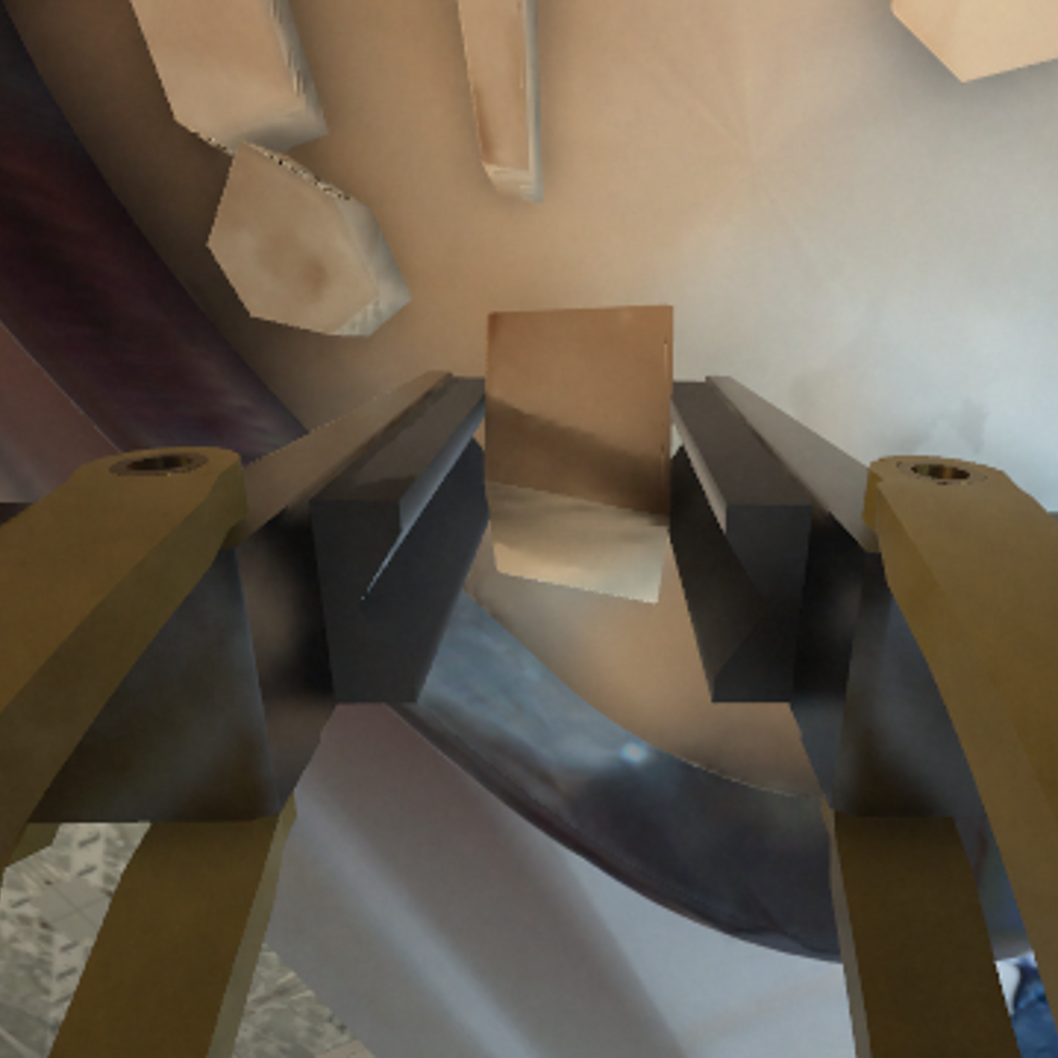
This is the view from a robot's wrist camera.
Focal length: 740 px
The flat rectangular slab at (556, 527) — how wide is it in reality? [centimetres] 2.7
Give me the longest visible dimension of the flat rectangular slab at (556, 527). [centimetres] 4.6
What's the distance from my viewpoint to the flat rectangular slab at (556, 527)? [centimetres] 11.8
